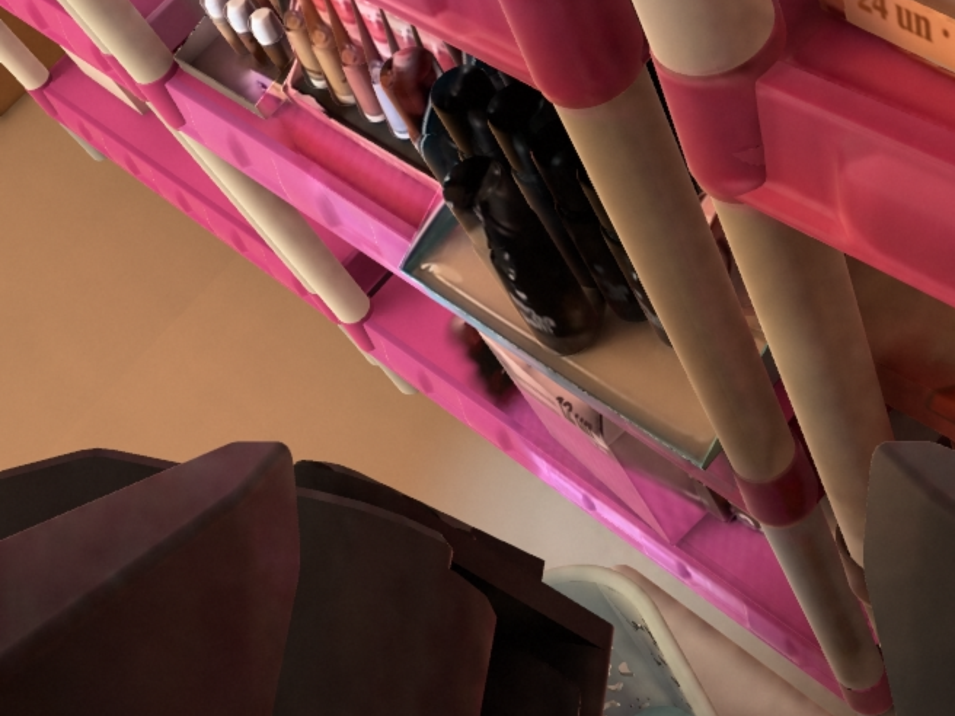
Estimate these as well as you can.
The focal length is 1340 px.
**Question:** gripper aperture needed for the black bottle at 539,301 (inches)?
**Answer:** 1.3 inches.

